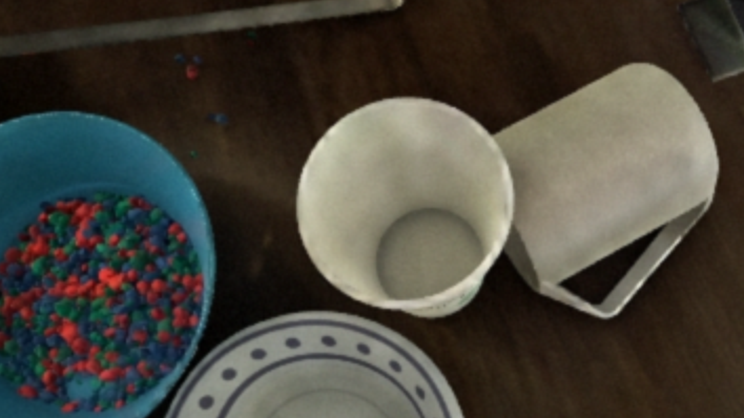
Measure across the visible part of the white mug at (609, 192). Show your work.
Real size: about 10.0 cm
Edge pixels: (560, 100), (651, 272)
Apparent size = sqrt((651 - 560)^2 + (272 - 100)^2) = 195 px
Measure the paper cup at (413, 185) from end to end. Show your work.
Real size: about 8.9 cm
Edge pixels: (356, 300), (453, 107)
Apparent size = sqrt((453 - 356)^2 + (300 - 107)^2) = 216 px
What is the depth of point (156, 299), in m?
0.411
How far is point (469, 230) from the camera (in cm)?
41.3
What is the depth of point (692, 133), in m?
0.344
